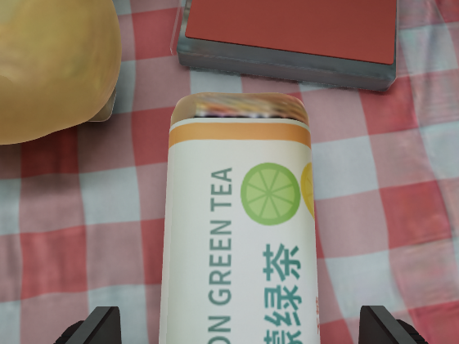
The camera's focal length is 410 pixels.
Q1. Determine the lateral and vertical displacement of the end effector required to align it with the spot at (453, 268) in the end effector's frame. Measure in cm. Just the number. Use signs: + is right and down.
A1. [+10.7, -0.4]

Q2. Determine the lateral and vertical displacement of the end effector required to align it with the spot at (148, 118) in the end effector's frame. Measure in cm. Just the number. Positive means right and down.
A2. [-4.9, -7.9]

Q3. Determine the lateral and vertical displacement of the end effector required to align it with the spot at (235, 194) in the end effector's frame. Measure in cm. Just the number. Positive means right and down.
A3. [-0.2, -4.7]

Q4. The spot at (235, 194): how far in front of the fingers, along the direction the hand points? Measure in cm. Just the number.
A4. 0.7

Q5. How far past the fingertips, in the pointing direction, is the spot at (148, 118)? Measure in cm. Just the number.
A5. 8.6

